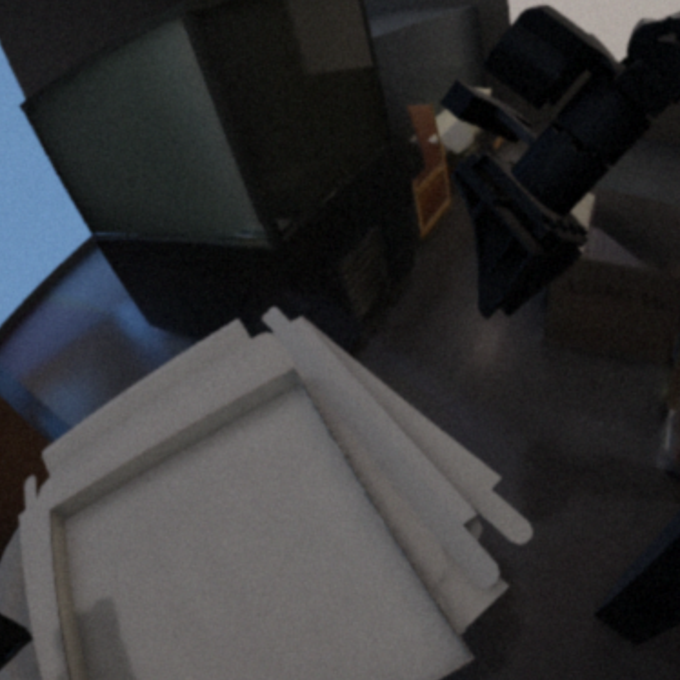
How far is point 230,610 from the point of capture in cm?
36.1

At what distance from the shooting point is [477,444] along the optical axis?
50.77 inches

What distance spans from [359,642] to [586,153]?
412mm

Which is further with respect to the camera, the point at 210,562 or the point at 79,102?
the point at 79,102

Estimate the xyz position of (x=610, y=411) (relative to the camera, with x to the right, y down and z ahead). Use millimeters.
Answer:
(832, 203, 1236)

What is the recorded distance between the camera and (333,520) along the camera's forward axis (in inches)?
15.83

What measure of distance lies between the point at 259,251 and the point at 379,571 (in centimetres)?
101.4

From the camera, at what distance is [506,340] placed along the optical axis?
1.549 m

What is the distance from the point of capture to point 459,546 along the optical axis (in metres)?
0.350

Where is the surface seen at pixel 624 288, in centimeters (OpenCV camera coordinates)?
(83.4, -17.9, 118.0)

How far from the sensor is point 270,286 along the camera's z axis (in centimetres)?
132.7

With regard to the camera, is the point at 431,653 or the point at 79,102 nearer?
the point at 431,653

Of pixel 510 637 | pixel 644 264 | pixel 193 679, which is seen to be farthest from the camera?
pixel 644 264

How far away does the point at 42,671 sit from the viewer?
343 mm

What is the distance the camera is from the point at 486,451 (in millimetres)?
1264

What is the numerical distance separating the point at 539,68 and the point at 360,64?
125.6 cm

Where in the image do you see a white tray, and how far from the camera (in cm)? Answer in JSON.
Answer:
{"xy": [220, 648], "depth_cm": 33.5}

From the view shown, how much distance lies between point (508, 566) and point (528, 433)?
41.8cm
